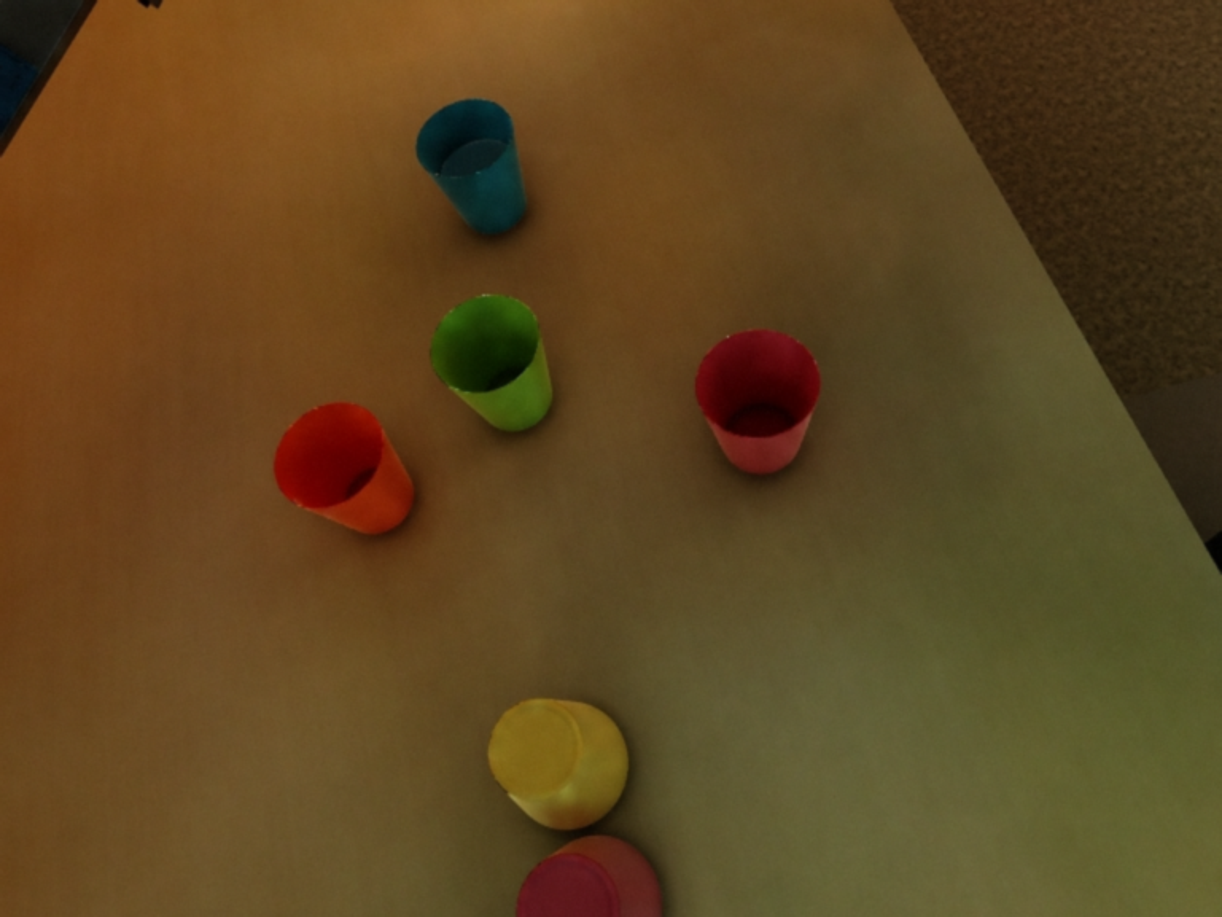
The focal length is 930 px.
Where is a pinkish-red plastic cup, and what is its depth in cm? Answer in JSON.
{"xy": [774, 373], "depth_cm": 61.5}
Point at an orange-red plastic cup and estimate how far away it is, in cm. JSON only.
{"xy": [358, 487], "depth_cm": 67.9}
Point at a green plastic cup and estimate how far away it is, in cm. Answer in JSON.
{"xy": [509, 354], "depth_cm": 68.2}
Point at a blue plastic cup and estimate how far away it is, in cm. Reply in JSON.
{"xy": [482, 132], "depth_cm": 73.1}
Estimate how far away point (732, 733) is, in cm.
56.7
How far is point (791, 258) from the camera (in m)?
0.696
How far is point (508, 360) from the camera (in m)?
0.688
